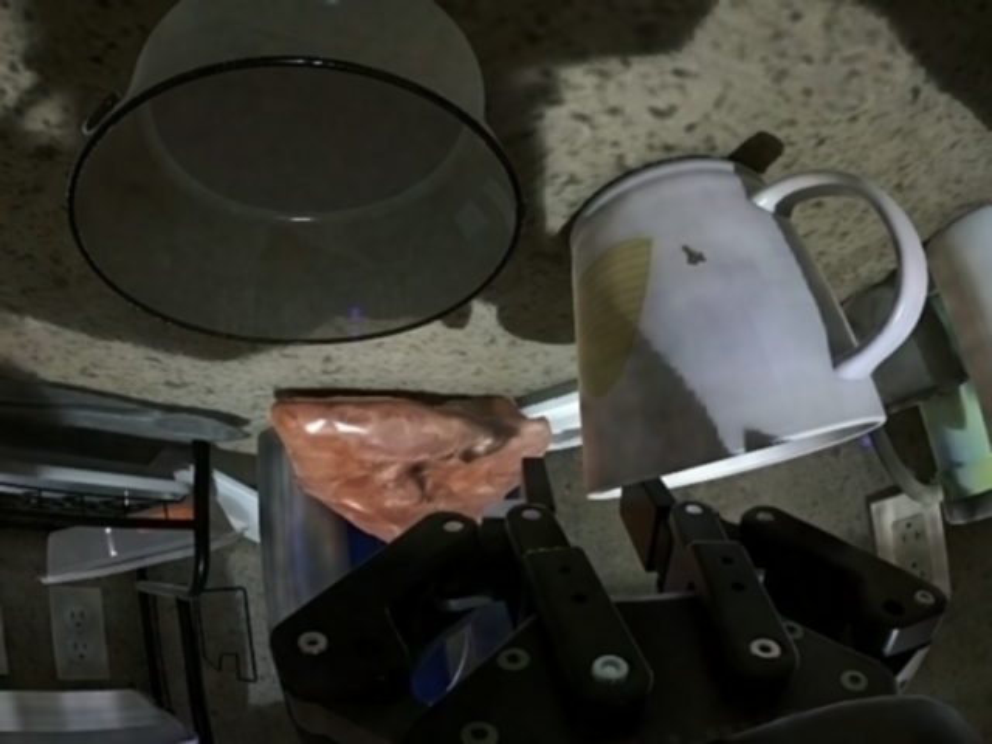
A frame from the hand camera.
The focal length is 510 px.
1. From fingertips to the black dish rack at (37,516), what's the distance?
About 381 millimeters.
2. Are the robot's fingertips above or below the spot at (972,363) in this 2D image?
Below.
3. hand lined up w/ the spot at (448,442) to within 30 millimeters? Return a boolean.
False
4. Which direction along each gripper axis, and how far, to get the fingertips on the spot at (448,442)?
61 millimeters left, 50 millimeters down, 173 millimeters forward.
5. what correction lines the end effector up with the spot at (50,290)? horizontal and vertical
222 millimeters left, 72 millimeters up.
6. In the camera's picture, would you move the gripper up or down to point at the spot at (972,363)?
Up.
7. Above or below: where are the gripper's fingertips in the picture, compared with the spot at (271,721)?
Above.
